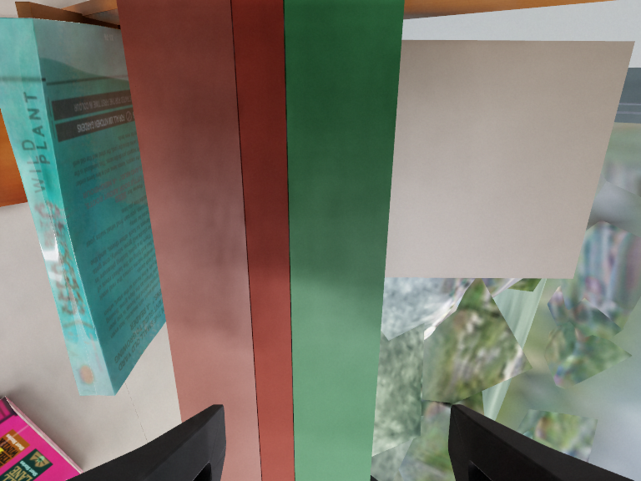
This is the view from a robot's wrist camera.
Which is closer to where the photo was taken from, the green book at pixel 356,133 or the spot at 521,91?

the green book at pixel 356,133

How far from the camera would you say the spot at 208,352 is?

around 0.136 m

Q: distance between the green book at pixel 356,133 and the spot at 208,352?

around 0.083 m

